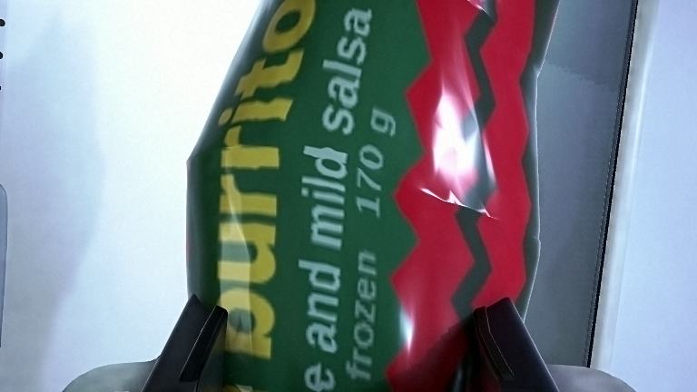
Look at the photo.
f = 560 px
Point (491, 270) appears at a camera distance of 8.8 cm.
The distance from the camera to point (160, 23) is 31.0 cm.
The camera sees point (20, 41) at a depth of 28.9 cm.
The camera sees point (413, 124) at a depth of 8.6 cm.
The range from the camera to point (638, 56) is 17.7 cm.
